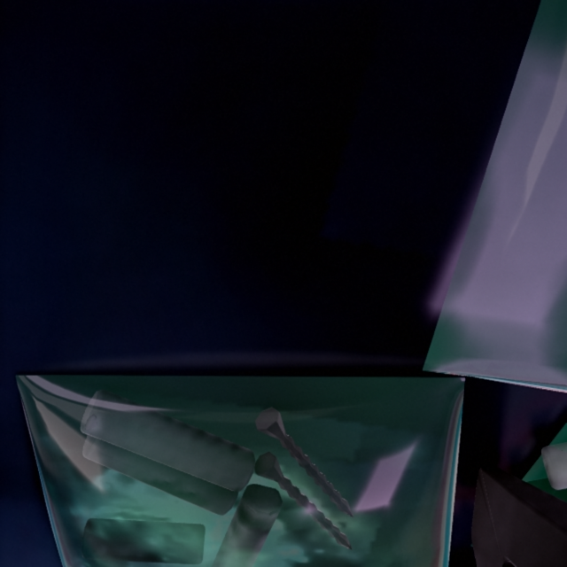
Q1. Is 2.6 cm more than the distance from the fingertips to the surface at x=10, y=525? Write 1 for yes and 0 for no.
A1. 0

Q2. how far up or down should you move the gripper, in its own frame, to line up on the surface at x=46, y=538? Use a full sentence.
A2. Measured in the wrist cam image, the surface at x=46, y=538's vertical distance from the end effector's aim line is 1.4 cm down.

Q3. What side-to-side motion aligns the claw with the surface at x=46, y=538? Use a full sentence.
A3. Seen from the wrist camera, the surface at x=46, y=538 is offset from the fingertips by 3.3 cm to the left.

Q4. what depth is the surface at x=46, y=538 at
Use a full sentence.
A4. Seen from the camera, the surface at x=46, y=538 lies at a depth of 12.2 cm.

